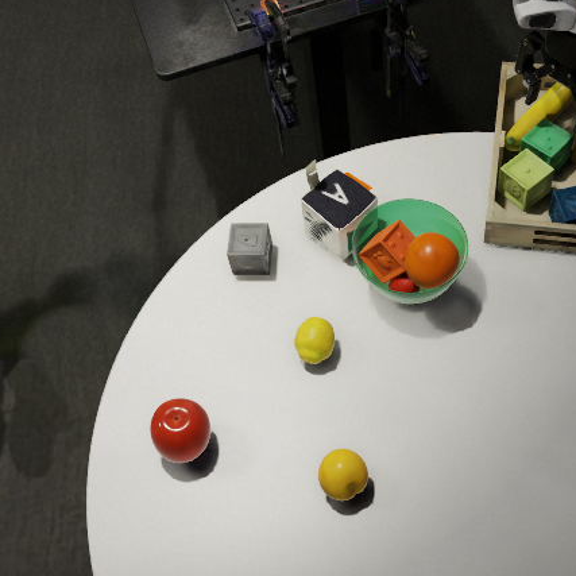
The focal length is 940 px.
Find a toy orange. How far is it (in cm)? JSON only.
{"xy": [424, 265], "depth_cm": 118.9}
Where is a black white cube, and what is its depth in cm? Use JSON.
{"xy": [341, 213], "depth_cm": 129.0}
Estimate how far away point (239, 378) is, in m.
1.258
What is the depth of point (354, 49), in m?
2.619
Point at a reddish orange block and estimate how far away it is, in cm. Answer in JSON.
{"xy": [394, 250], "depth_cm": 124.8}
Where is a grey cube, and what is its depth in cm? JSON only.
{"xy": [251, 247], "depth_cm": 131.0}
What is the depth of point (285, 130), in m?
2.481
